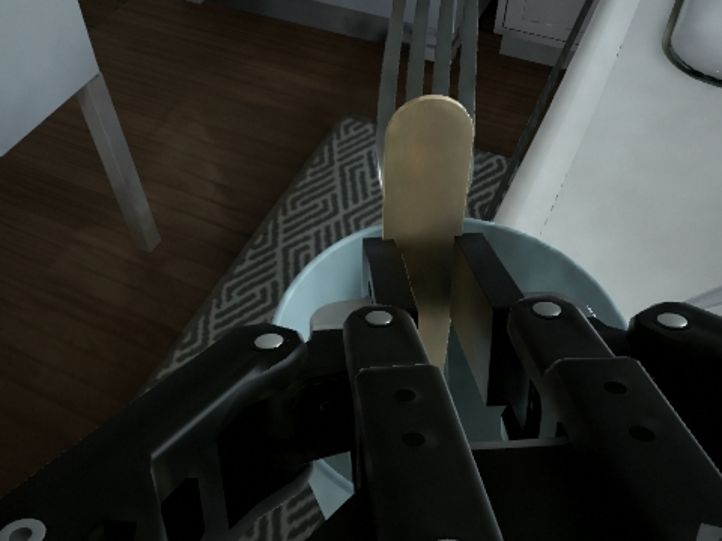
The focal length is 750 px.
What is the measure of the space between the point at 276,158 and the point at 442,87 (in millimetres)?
1628

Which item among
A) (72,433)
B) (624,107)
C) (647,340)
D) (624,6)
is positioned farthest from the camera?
(72,433)

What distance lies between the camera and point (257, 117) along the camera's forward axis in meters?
1.89

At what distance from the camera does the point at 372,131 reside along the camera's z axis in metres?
1.84

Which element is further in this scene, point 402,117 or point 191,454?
point 402,117

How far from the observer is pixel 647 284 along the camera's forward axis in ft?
1.18

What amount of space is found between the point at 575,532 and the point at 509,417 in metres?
0.05

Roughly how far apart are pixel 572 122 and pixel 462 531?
1.303 feet

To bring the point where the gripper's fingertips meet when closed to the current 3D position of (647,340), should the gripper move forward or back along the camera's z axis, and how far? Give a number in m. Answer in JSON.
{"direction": "back", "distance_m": 0.051}

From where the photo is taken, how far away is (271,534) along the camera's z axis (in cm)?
118.7

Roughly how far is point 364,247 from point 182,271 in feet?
4.74

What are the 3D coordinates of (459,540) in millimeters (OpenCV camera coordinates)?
(9, 26, 72)

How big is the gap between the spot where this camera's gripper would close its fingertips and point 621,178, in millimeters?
275

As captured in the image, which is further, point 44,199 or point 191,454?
point 44,199

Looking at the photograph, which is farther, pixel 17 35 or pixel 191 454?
pixel 17 35

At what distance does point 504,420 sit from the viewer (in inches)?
5.32

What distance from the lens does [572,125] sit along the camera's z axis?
0.44 metres

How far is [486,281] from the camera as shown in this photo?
0.465 ft

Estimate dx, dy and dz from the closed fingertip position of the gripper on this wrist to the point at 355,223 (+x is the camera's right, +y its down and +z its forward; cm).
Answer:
(-2.5, -10.5, 146.8)

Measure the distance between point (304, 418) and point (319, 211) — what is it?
1.56 m

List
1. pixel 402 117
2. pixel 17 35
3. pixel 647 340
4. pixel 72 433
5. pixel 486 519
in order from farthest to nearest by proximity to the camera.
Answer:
1. pixel 72 433
2. pixel 17 35
3. pixel 402 117
4. pixel 647 340
5. pixel 486 519

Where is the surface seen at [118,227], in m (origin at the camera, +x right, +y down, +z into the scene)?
(-0.541, -0.095, 1.635)

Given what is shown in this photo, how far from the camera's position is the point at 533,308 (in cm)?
12.5

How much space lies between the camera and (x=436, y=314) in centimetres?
17.9

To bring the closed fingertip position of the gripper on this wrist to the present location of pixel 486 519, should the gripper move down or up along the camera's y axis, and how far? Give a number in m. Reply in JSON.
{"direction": "down", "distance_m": 0.024}

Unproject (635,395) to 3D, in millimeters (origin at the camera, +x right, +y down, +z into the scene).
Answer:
(34, 16, 94)

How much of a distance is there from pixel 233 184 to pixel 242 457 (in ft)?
5.39
